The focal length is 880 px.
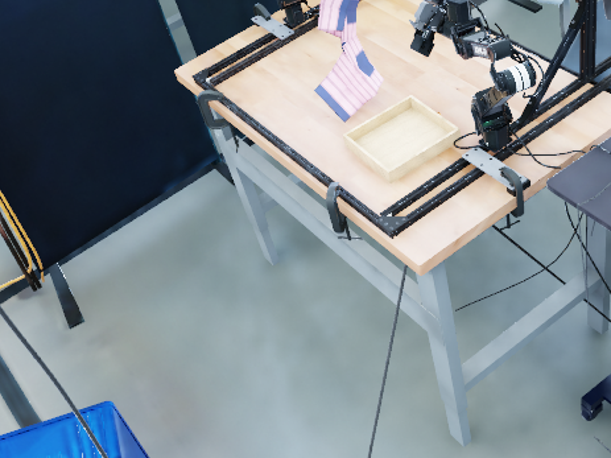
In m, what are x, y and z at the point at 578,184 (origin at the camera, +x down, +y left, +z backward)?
(-0.102, -0.621, -1.979)

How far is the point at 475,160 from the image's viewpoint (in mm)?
2226

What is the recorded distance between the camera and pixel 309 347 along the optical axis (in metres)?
3.136

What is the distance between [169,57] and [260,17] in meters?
0.666

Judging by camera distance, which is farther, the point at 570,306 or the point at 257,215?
the point at 257,215

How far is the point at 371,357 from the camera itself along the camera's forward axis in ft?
9.989

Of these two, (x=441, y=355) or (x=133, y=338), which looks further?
(x=133, y=338)

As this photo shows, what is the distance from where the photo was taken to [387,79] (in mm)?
2591

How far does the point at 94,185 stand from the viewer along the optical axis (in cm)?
355.5

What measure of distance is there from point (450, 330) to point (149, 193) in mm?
1811

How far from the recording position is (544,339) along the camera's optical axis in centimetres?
292.9

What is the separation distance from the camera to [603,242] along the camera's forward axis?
257.7cm

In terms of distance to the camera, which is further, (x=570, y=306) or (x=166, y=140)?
(x=166, y=140)

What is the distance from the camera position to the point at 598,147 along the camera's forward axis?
6.720 ft

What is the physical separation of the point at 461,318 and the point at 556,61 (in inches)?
43.76

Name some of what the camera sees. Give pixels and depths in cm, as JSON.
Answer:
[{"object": "trousers", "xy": [362, 78], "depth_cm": 242.8}, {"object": "box", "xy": [400, 126], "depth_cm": 242.2}]

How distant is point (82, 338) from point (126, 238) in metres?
0.530

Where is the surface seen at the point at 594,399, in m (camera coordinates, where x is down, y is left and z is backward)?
(0.515, -0.875, -2.612)
